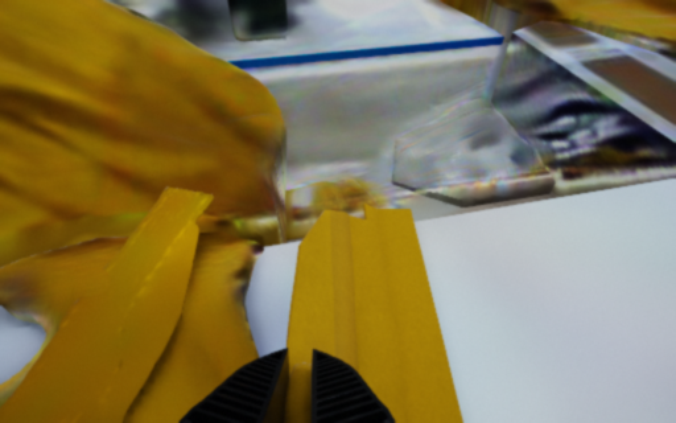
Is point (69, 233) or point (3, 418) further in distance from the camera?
point (69, 233)

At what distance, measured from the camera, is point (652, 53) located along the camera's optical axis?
561mm

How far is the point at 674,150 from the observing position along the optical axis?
1.366 feet

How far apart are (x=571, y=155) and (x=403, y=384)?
0.48 metres

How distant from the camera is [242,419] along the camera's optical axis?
0.355 feet

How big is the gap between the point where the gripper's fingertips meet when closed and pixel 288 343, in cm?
2.5

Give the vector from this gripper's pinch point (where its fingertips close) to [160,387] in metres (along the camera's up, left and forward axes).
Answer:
(-0.031, 0.082, 0.062)

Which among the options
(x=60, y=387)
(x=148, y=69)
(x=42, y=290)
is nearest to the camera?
(x=60, y=387)

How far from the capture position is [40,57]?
0.40 meters

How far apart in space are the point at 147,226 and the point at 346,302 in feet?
0.53

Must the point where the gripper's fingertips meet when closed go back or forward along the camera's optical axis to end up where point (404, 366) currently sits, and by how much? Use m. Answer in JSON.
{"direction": "forward", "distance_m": 0.084}

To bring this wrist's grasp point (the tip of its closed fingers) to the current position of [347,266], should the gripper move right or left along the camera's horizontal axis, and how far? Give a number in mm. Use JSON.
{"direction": "right", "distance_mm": 21}

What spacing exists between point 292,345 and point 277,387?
1.73 inches

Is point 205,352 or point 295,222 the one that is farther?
point 295,222

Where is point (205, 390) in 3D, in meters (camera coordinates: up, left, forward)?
(-0.096, 0.071, 0.203)

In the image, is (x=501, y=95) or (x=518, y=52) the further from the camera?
(x=501, y=95)

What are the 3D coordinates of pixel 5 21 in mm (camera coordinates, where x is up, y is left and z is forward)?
(202, 354, 404)

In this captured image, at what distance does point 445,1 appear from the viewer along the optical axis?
79.6 cm

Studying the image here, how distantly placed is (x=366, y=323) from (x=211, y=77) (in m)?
0.43

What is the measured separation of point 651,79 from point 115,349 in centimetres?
66.8

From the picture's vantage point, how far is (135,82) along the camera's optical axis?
1.512 ft

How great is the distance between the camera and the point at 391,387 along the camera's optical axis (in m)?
0.21

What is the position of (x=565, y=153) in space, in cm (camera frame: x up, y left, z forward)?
(8.4, -33.4, 55.6)

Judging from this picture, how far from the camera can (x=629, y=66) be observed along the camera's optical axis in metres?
0.53

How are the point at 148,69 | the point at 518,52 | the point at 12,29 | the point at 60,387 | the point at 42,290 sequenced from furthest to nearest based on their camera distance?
the point at 518,52 > the point at 148,69 > the point at 12,29 > the point at 42,290 > the point at 60,387

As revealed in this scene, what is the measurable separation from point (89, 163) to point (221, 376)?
0.26m

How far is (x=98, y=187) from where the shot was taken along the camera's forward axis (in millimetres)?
338
